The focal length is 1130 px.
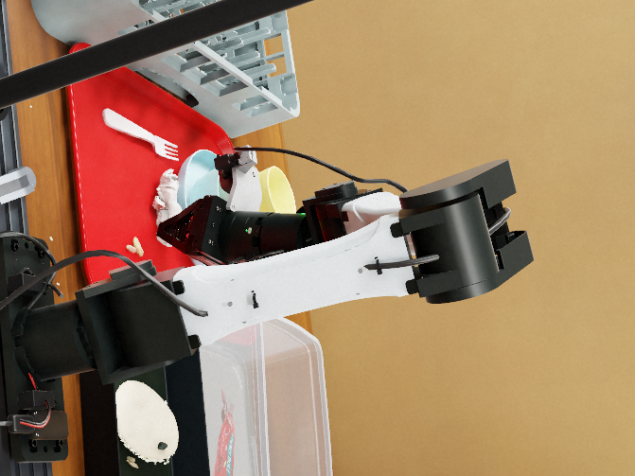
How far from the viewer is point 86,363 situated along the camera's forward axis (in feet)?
3.060

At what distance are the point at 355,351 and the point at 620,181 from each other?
454mm

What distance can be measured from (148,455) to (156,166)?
37.3cm

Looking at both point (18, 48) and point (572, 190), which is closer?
point (18, 48)

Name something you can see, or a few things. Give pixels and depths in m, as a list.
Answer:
- white fork (130, 130): 1.280 m
- crumpled white napkin (167, 202): 1.303 m
- white rice (145, 434): 1.143 m

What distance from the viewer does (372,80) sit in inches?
69.11

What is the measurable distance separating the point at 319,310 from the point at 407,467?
269 millimetres

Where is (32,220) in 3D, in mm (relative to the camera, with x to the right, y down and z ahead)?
(-274, -17, 1074)

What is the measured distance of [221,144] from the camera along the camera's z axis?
1527mm

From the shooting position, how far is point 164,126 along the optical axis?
1.383 meters

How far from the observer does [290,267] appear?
913 millimetres

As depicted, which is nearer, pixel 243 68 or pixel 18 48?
pixel 18 48

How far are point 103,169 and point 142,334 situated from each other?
1.112ft

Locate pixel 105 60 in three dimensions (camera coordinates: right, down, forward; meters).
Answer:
(-0.178, -0.149, 0.939)

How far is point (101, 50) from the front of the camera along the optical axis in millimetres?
938

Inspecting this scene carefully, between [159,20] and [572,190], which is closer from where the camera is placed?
[159,20]

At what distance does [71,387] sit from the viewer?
1073 mm

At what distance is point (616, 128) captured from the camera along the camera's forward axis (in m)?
1.614
